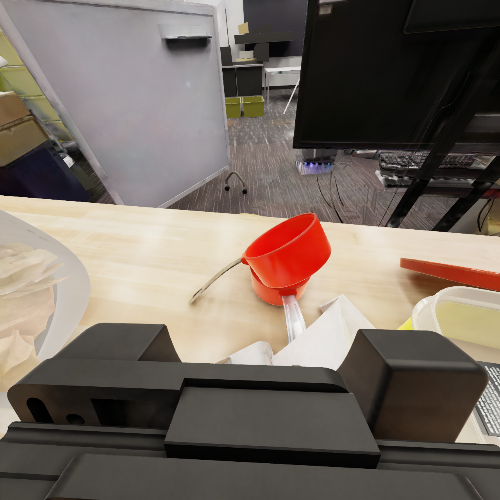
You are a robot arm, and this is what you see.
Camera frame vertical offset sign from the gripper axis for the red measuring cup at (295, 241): up
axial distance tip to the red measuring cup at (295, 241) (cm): 2.5
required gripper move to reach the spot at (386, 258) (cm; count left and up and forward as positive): [-16.2, 4.0, 12.1]
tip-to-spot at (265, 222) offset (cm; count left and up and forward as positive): [-1.2, 7.3, 18.7]
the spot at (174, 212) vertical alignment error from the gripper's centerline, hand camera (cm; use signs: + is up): 8.3
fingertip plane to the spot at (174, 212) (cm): 21.2
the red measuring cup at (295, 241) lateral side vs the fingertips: right
